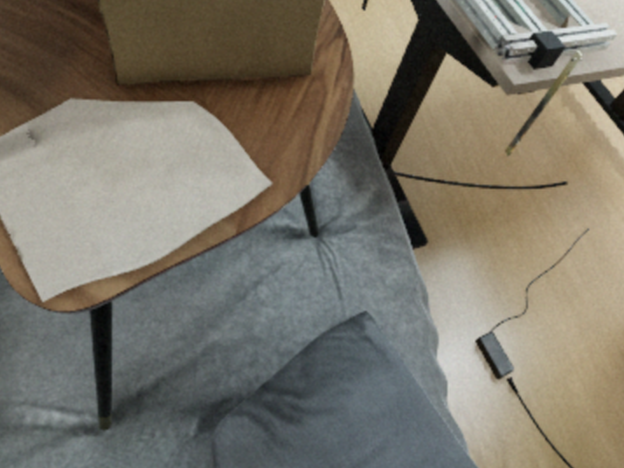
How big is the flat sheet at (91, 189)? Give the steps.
Physical size ~ 19.7 cm
Endpoints: (8, 233), (221, 123)
Apparent size = sqrt((221 - 8)**2 + (233 - 123)**2) = 240 px
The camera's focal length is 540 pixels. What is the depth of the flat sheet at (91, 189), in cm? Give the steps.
Depth = focal length * physical size / apparent size = 540 * 19.7 / 240 = 44.3 cm
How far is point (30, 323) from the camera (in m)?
0.808
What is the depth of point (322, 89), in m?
0.587
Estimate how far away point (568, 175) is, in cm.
195.3
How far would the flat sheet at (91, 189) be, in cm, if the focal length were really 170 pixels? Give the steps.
Depth = focal length * physical size / apparent size = 170 * 19.7 / 240 = 14.0 cm
